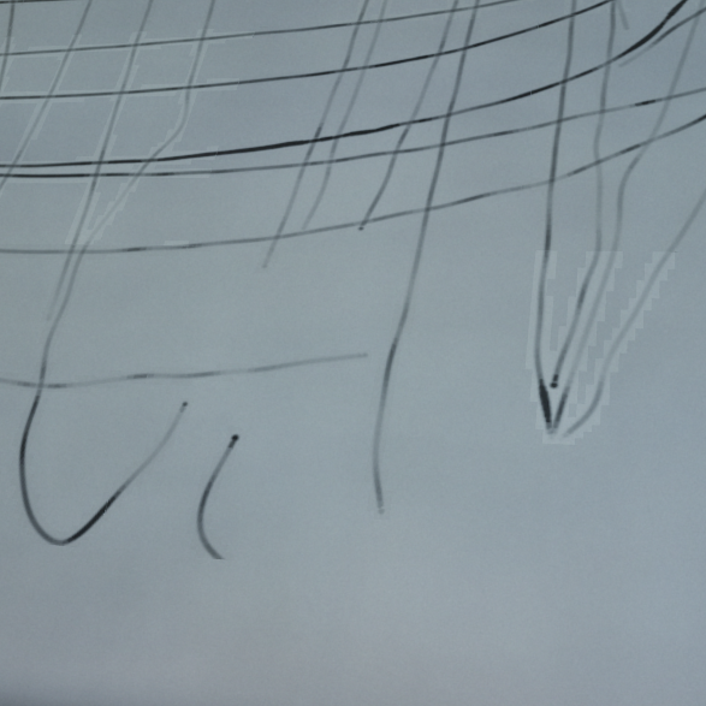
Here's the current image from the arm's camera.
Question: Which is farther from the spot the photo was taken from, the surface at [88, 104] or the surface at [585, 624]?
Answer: surface at [88, 104]

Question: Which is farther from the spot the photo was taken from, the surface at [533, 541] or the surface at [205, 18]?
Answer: surface at [205, 18]

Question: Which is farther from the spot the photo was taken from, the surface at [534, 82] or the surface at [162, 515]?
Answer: surface at [534, 82]

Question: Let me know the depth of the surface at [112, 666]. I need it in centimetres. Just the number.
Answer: 25.6

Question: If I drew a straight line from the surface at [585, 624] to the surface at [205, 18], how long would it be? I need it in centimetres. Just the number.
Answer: 25.9

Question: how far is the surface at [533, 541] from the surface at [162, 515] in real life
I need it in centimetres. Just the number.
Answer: 9.5

